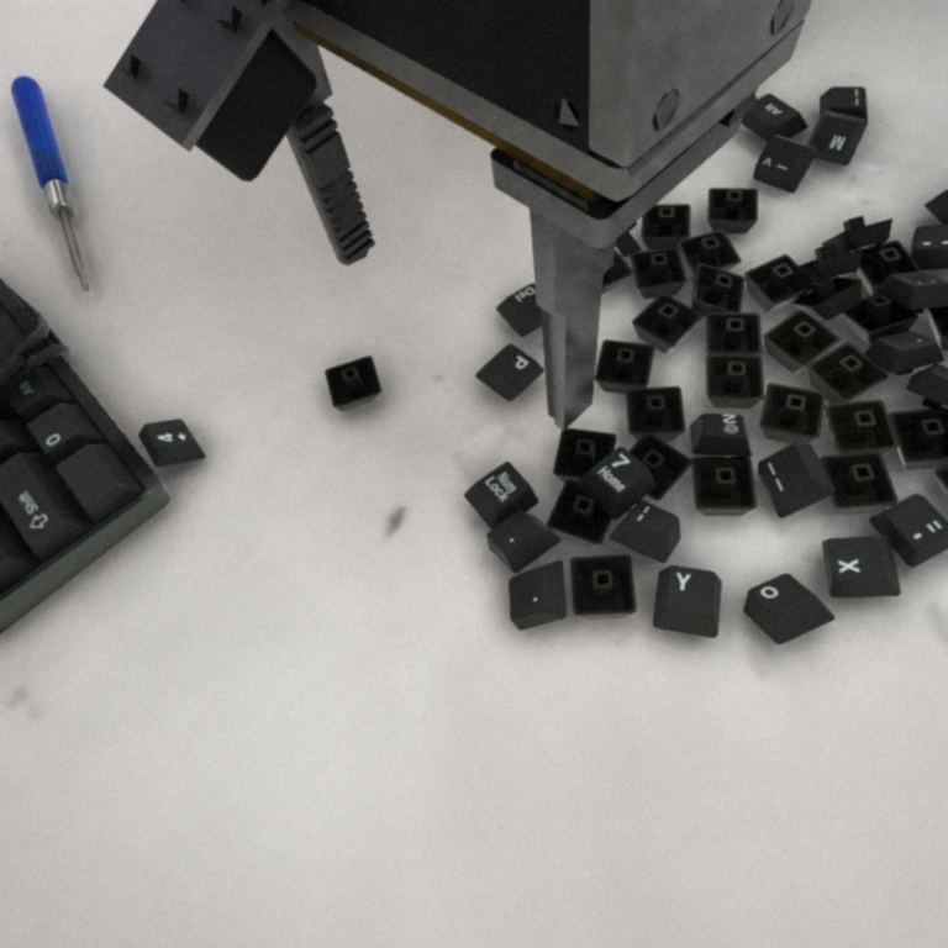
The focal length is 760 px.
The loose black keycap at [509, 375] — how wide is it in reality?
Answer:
1.7 cm
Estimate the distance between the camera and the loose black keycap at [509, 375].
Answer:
26.3 cm
